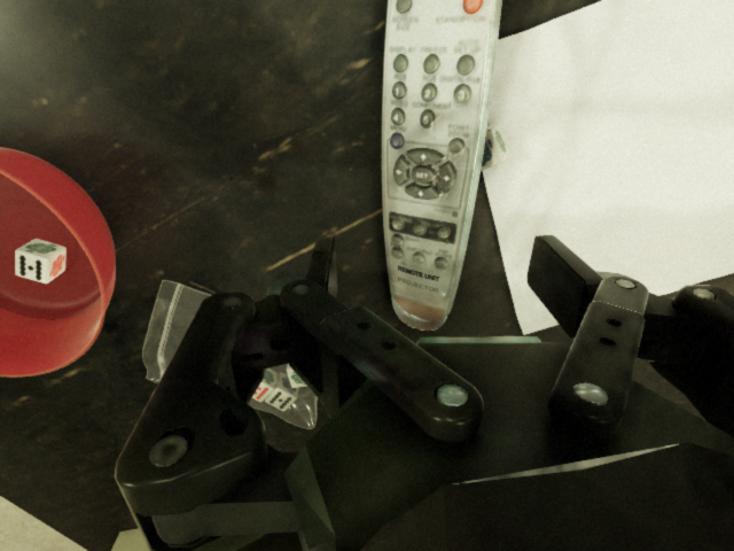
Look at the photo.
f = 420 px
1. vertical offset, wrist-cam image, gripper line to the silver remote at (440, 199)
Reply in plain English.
Viewed through the wrist-mounted camera, the silver remote is displaced vertically from the gripper's boresight by 1.1 cm up.
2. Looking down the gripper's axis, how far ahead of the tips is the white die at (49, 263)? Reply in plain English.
The gripper's remaining advance to be level with the white die at (49, 263) is 3.9 cm.
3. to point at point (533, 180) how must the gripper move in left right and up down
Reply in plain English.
The horizontal and vertical correction to target point (533, 180) is 6.1 cm right and 1.2 cm up.
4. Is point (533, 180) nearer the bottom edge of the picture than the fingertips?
No.
